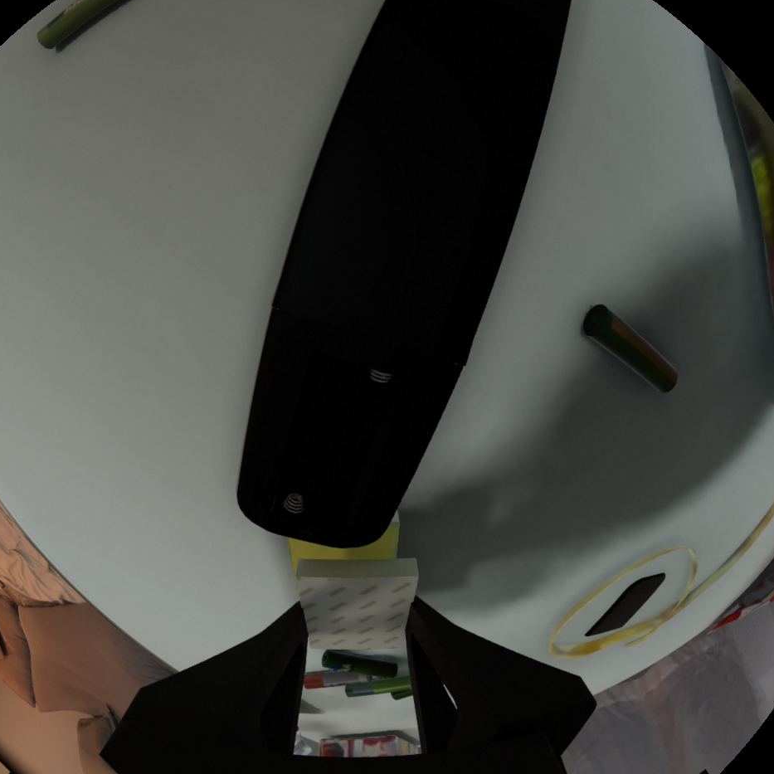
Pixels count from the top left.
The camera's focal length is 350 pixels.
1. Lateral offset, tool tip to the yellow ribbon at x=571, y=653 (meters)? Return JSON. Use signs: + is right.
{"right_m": 0.155}
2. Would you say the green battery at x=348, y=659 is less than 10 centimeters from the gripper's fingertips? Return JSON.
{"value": true}
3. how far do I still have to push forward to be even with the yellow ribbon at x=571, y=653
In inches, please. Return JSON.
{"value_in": 2.0}
